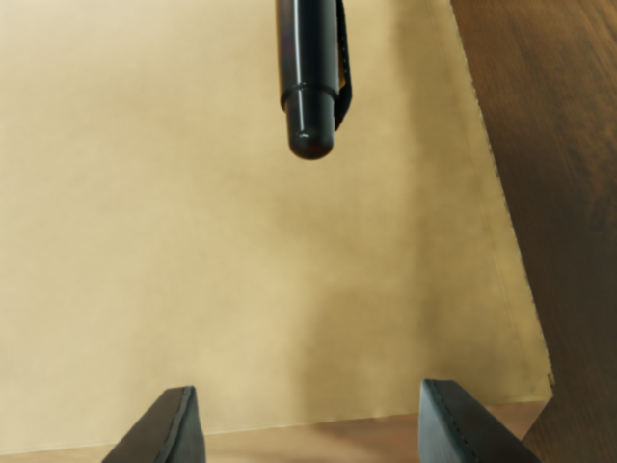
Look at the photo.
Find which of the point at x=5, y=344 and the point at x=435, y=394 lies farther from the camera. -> the point at x=5, y=344
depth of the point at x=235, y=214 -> 16.2cm
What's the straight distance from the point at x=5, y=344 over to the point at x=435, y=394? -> 9.7cm
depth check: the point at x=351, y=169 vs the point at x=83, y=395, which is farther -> the point at x=351, y=169
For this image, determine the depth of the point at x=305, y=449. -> 15.1cm
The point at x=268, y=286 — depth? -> 15.3cm
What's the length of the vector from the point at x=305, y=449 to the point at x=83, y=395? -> 4.7cm
